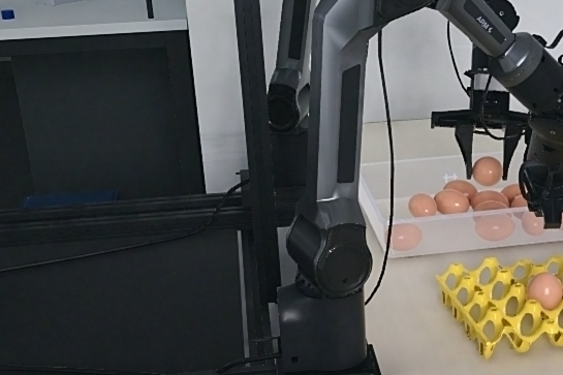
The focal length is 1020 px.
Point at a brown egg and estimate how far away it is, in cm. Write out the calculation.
Pixel: (486, 174)
Edges: (472, 171), (503, 171)
Apparent span = 503 - 472 = 31 px
Real span ≈ 4.2 cm
Depth = focal length × real span / apparent span = 1020 × 4.2 / 31 = 138.2 cm
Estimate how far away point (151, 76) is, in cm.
264.7
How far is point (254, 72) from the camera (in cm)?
123.2
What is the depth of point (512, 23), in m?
1.440
